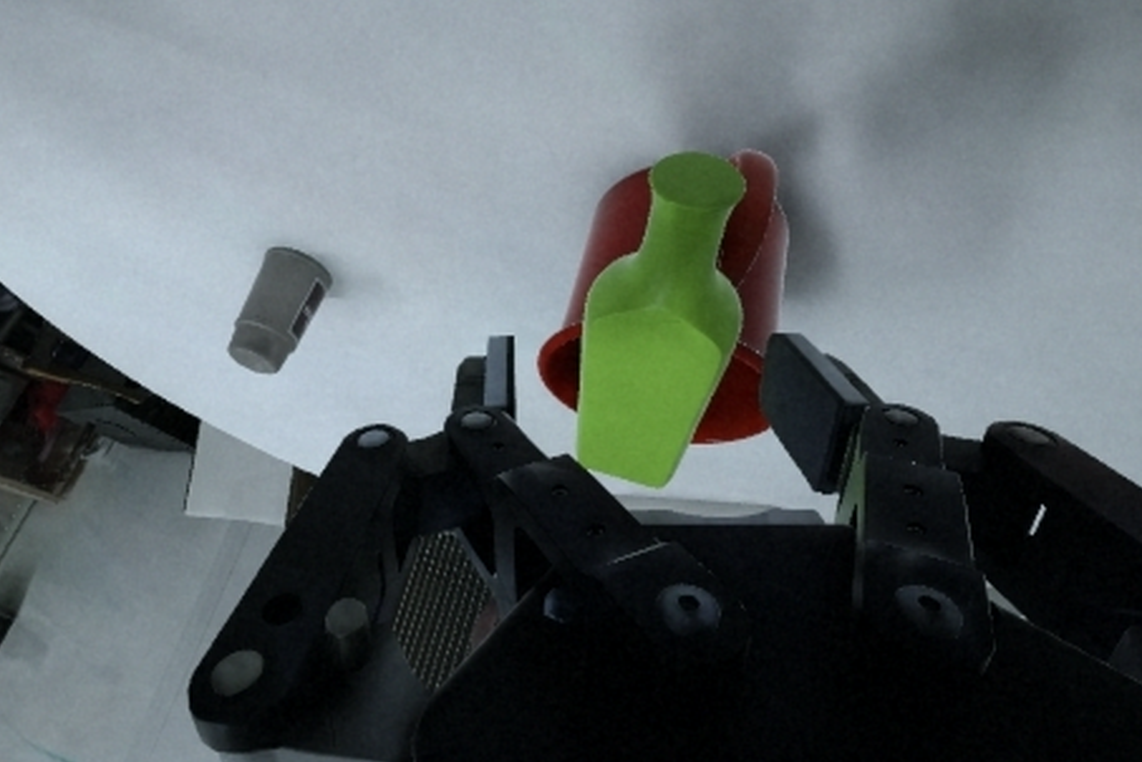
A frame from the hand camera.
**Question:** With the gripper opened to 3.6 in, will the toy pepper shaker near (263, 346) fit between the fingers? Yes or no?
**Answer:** yes

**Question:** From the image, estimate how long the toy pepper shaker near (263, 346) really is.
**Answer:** The actual length of the toy pepper shaker near (263, 346) is close to 3 in.

